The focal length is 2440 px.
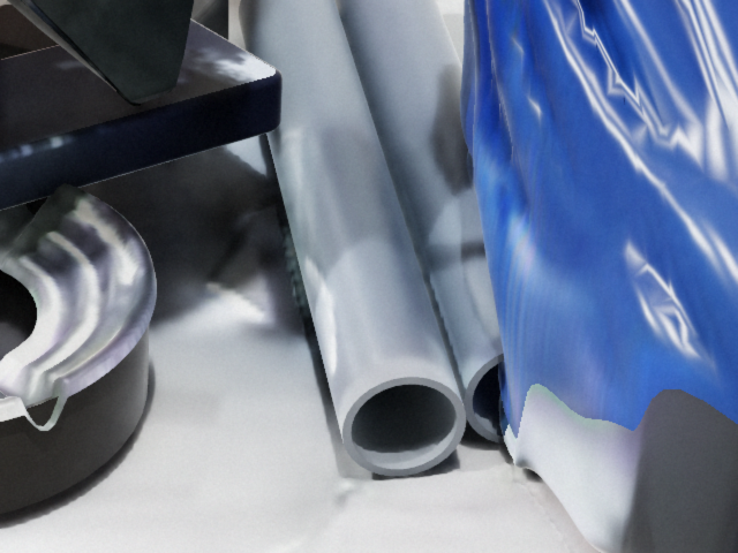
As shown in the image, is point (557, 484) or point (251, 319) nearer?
point (557, 484)

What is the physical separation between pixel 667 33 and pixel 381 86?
138mm

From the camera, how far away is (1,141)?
0.48 m

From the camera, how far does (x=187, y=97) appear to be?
1.665ft

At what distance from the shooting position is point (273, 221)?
1.769 feet

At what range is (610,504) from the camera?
0.43m

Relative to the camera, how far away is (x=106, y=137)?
49.5 centimetres

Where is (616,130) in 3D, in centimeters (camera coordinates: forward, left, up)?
(41.8, -4.2, 2.5)

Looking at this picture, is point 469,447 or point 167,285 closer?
point 469,447

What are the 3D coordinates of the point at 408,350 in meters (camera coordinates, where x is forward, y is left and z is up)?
(0.460, -0.008, -0.014)

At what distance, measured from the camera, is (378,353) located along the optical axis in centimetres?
46.0

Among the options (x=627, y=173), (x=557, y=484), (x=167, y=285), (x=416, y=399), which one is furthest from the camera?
(x=167, y=285)

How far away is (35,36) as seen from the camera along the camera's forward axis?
55.8 cm

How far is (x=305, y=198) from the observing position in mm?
510

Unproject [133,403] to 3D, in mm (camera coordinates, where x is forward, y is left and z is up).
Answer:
(465, 45, -24)

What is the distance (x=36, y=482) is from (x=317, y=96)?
128 millimetres

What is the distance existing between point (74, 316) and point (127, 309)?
0.43 inches

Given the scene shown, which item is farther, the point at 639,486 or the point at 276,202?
the point at 276,202

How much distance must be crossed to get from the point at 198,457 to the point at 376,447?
34 millimetres

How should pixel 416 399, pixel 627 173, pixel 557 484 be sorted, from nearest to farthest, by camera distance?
1. pixel 627 173
2. pixel 557 484
3. pixel 416 399

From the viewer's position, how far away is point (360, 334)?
0.47 metres

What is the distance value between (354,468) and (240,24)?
15.6cm

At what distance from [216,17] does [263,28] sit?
0.01m
